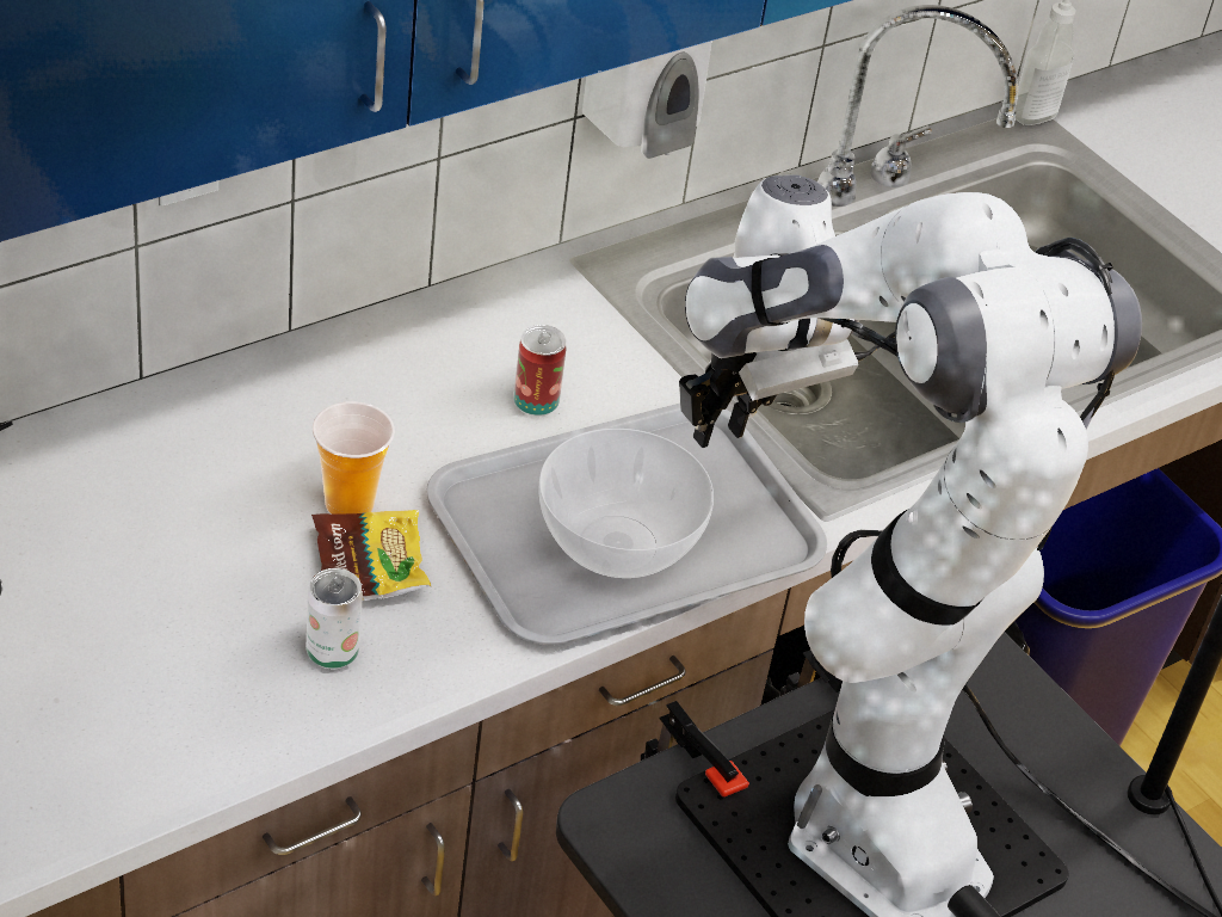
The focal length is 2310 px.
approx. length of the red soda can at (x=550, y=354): 11 cm
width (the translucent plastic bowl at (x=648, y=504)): 20 cm
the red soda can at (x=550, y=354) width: 6 cm
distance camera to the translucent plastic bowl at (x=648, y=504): 270 cm
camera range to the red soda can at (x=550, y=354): 274 cm
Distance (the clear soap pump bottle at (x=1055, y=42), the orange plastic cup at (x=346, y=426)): 128 cm
